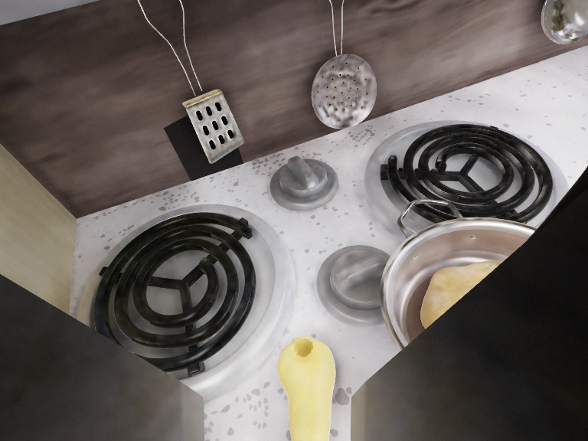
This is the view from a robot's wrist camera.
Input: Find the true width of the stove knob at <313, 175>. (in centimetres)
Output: 3.7 centimeters
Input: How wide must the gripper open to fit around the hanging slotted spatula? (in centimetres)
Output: 2.9 centimeters
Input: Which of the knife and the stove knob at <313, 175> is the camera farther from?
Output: the stove knob
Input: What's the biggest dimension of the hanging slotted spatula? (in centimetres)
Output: 4.2 centimeters
